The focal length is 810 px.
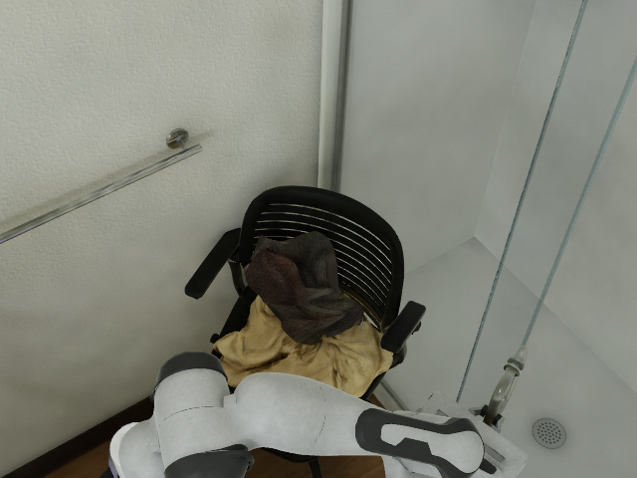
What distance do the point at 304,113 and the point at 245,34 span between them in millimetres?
343

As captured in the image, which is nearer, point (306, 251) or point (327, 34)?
point (327, 34)

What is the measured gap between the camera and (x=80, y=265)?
195.9 centimetres

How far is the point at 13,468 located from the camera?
93.55 inches

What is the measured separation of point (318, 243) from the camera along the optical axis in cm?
212.1

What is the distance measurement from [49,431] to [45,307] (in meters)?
0.556

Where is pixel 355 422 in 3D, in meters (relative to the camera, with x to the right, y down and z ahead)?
(0.054, 0.264, 1.167)

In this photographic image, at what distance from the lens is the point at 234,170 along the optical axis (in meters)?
2.059

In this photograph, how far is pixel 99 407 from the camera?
2.425 meters

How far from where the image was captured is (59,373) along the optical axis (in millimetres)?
2199

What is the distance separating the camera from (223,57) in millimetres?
1781

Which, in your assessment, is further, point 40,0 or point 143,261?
point 143,261

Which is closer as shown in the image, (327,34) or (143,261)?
(327,34)

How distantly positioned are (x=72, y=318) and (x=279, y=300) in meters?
0.537

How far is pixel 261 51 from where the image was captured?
72.30 inches

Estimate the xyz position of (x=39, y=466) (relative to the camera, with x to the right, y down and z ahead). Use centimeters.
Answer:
(-84.7, 69.0, 243.0)

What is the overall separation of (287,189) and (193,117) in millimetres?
336
